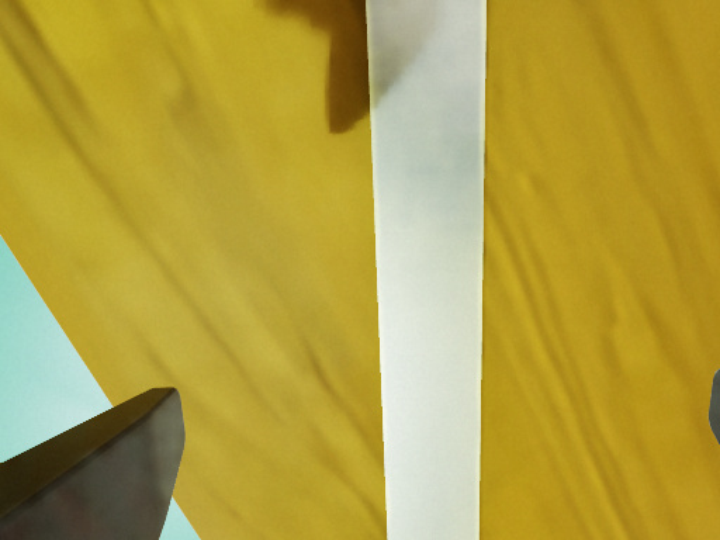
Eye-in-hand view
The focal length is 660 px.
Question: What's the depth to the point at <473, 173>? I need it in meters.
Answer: 0.157 m

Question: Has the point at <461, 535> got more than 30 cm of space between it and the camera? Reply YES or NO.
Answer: NO

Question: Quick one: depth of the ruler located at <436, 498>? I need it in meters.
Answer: 0.186 m

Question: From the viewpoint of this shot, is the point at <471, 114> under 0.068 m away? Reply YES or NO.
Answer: NO

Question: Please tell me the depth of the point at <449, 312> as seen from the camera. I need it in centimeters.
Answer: 16.8 cm

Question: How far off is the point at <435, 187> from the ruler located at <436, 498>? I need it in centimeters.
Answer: 8.9 cm

